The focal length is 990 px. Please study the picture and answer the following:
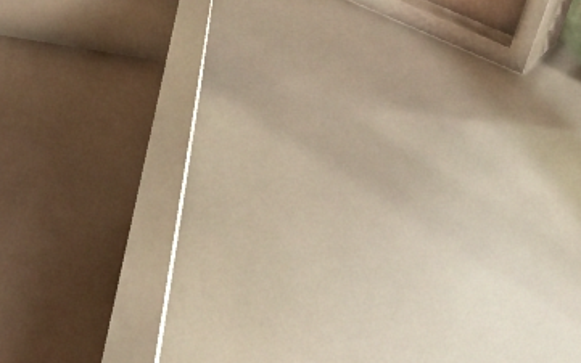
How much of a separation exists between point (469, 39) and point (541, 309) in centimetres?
15.4

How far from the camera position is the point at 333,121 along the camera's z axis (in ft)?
1.103

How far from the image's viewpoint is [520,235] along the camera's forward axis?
0.301m

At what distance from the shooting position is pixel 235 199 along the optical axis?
0.290 m

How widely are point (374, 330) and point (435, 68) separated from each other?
156 mm

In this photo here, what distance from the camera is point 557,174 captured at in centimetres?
33.4

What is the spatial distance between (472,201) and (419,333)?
0.225 ft

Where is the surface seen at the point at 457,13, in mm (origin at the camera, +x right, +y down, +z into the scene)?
(68, -68, 407)

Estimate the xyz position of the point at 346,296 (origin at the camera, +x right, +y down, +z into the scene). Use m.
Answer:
(0.015, 0.031, 0.263)

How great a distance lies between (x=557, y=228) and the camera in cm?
30.7

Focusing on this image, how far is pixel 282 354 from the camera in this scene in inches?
9.48

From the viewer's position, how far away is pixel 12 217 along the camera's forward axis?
24.2cm

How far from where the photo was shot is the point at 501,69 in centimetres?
39.1

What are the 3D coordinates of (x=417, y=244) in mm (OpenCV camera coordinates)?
(37, 19, 287)

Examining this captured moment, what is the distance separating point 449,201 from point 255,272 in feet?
0.251

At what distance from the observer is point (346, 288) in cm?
26.6
